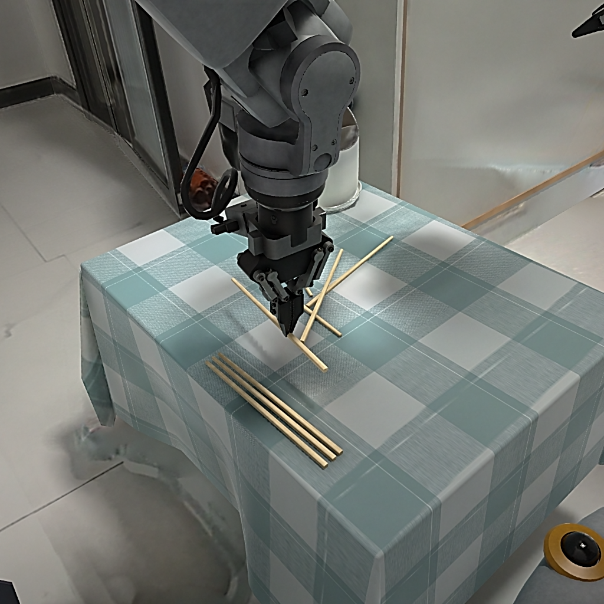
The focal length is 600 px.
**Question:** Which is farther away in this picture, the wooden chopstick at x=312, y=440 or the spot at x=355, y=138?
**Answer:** the spot at x=355, y=138

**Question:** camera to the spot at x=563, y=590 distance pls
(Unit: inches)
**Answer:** roughly 25.2 inches

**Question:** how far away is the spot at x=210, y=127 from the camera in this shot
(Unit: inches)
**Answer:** roughly 18.4 inches

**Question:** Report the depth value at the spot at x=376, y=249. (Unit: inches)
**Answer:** roughly 33.4 inches

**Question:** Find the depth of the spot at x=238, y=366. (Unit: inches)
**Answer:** roughly 26.7 inches

